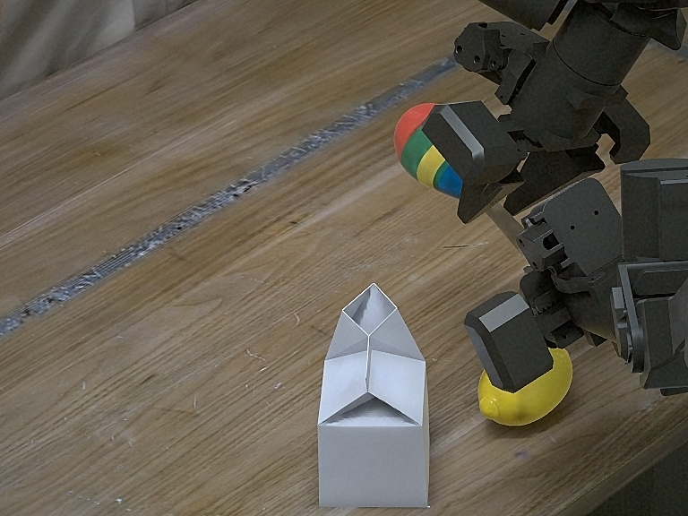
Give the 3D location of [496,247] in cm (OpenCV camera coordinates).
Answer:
(12.5, -0.8, 229.3)

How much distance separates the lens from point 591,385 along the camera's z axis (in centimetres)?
213.4

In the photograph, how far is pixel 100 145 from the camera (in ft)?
7.987

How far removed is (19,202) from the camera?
92.97 inches

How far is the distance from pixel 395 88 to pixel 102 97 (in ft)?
0.862

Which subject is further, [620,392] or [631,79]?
[631,79]

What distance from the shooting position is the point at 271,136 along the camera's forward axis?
2.442 meters

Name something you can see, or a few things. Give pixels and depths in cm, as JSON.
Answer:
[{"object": "white milk carton", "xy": [353, 414], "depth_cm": 197.9}]

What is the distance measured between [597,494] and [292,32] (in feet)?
2.328

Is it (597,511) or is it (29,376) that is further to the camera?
(597,511)

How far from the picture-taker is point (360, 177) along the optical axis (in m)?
2.384

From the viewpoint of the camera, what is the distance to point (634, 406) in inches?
83.15

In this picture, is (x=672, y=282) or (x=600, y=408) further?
(x=600, y=408)

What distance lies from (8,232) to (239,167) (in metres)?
0.213

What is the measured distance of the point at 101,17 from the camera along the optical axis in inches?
101.57

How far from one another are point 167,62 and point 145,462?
58.9 cm

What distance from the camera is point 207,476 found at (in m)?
2.050

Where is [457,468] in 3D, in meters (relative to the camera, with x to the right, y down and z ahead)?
(0.083, 0.154, 2.053)
